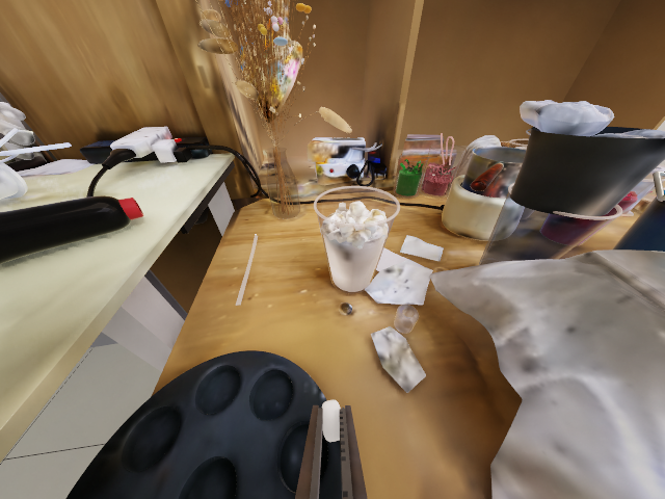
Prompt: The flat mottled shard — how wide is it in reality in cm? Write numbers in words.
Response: four centimetres

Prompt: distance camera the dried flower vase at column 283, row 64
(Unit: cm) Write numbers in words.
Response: twenty-nine centimetres

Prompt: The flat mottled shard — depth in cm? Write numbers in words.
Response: nineteen centimetres

